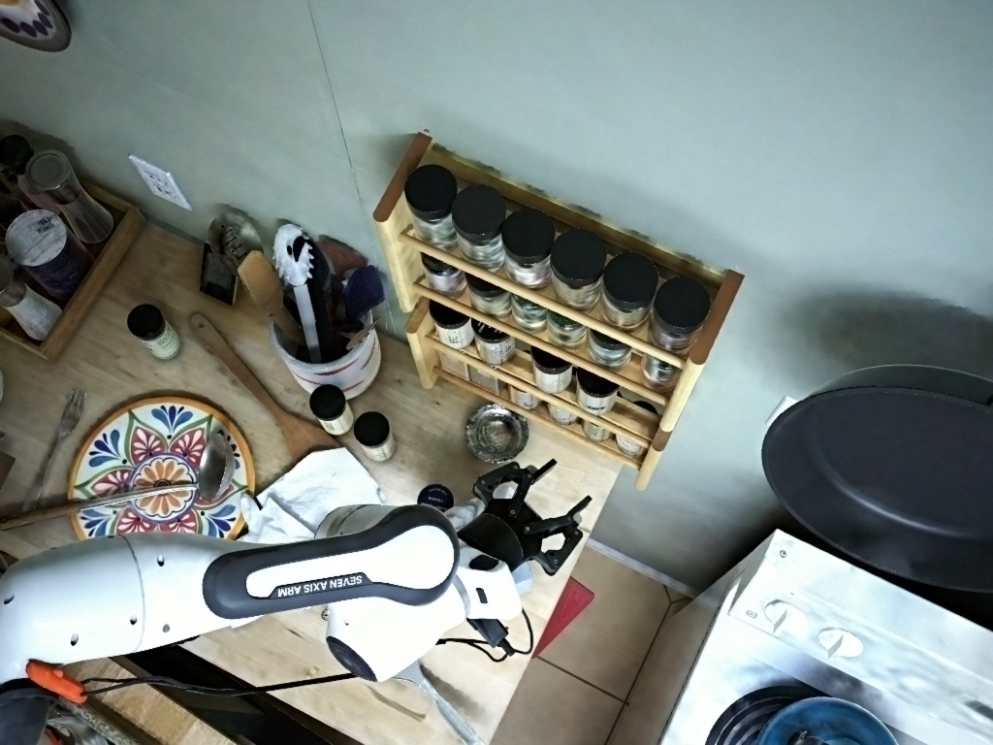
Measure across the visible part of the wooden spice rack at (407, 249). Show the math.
Real span ≈ 32.3 cm
Opposite edges: (378, 203), (708, 355)
Span in pixels = sqrt((708 - 378)^2 + (355 - 203)^2) = 363 px
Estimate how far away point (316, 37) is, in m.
1.022
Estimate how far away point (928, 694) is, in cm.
147.7
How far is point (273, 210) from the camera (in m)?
1.529
